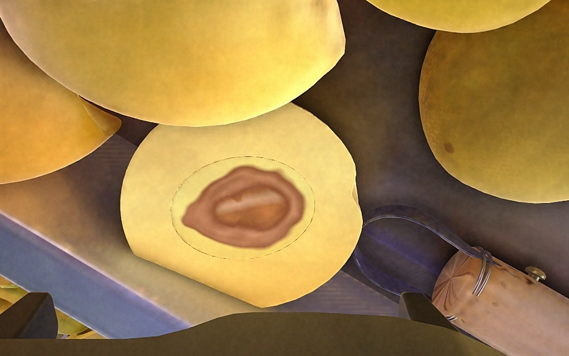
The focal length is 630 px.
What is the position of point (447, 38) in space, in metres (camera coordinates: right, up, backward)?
(0.040, 0.034, -0.154)

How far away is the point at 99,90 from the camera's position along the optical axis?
114 millimetres

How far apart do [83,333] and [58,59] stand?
0.573 metres

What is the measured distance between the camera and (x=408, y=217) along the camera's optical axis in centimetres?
17.5

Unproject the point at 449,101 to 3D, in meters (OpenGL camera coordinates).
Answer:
(0.040, 0.018, -0.152)

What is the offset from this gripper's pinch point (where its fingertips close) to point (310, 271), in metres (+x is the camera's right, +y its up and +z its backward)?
(0.019, 0.002, -0.044)

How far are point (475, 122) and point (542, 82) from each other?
0.017m

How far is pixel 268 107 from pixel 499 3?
0.155ft

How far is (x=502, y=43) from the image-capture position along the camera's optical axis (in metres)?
0.141

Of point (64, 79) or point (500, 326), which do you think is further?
point (500, 326)

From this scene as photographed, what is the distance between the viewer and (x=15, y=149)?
0.461 ft

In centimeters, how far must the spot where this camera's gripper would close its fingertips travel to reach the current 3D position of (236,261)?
4.3

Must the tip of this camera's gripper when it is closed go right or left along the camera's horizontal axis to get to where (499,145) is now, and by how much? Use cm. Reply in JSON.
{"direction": "right", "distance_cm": 6.2}

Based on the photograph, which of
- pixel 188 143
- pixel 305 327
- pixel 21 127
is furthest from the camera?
pixel 188 143

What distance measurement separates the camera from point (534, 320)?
17.5 centimetres

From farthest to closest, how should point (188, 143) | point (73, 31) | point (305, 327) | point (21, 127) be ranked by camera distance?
point (188, 143), point (21, 127), point (73, 31), point (305, 327)

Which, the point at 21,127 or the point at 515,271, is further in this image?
the point at 515,271

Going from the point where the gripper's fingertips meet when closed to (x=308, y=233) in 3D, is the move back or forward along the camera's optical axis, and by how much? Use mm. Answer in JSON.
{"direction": "forward", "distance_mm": 40}

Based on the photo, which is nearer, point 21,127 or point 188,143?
point 21,127

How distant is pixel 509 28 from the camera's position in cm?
14.0

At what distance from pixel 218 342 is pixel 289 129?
145 millimetres

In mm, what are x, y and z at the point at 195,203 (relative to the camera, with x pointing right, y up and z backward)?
(-24, -7, -168)

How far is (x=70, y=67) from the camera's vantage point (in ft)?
0.364

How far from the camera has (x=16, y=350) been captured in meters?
0.018

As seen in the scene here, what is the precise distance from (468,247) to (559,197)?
0.105 feet

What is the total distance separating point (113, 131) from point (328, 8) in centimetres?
7.5

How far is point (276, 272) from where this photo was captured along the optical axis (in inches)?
6.87
